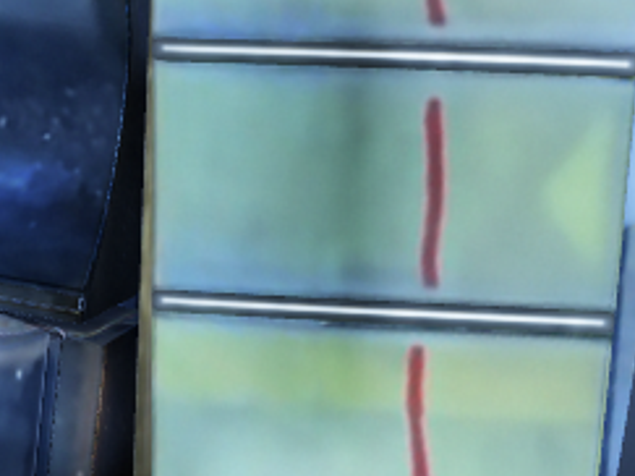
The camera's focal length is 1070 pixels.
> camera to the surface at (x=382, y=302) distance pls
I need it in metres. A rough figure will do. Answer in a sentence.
Looking through the camera, the surface at (x=382, y=302) is about 0.11 metres away.
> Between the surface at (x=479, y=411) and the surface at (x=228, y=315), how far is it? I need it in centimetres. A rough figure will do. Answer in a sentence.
The 3D distance between the surface at (x=228, y=315) and the surface at (x=479, y=411) comes to 3 centimetres.
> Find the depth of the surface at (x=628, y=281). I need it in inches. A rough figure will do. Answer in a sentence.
The surface at (x=628, y=281) lies at roughly 8 inches from the camera.
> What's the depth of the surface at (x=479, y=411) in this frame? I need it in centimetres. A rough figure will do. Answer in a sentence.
Relative to the camera, the surface at (x=479, y=411) sits at a depth of 11 centimetres.
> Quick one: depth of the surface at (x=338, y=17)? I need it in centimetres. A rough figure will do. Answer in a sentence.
The distance between the lens and the surface at (x=338, y=17) is 11 centimetres.
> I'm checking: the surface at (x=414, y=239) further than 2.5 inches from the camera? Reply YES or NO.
YES
